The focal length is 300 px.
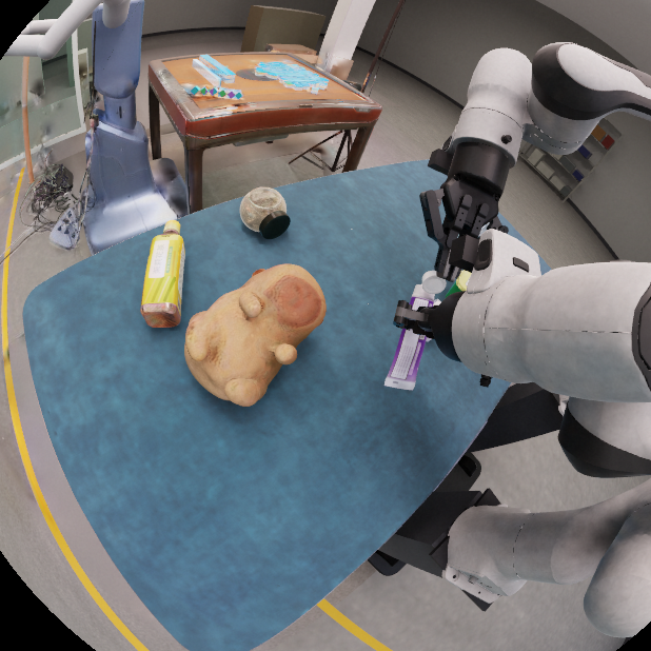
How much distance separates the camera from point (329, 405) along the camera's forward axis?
459 mm

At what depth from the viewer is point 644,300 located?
0.260 ft

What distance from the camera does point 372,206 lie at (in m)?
0.719

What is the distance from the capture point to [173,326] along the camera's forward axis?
44.2cm

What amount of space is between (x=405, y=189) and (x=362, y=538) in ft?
2.872

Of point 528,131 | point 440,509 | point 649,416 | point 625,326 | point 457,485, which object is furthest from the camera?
point 457,485

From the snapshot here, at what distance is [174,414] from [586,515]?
0.571 metres

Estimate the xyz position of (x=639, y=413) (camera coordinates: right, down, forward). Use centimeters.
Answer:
(22.4, 7.1, 12.1)

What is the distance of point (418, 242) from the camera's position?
700 millimetres

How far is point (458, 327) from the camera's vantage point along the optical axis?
22.8cm

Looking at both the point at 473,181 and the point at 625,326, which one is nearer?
the point at 625,326

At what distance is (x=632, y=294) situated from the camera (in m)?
0.084

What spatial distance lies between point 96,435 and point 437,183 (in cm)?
112.3

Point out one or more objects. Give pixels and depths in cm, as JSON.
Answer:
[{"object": "tan capybara plush", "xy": [291, 310], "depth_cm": 36.0}, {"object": "toothpaste tube", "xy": [401, 375], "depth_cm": 40.1}, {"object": "round jar", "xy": [274, 201], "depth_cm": 54.0}]

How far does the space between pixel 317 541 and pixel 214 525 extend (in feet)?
0.481

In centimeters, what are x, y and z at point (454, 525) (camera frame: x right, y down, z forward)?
(20.7, 34.6, 39.5)

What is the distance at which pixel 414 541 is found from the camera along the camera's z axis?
433 mm

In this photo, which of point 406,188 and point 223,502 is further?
point 406,188
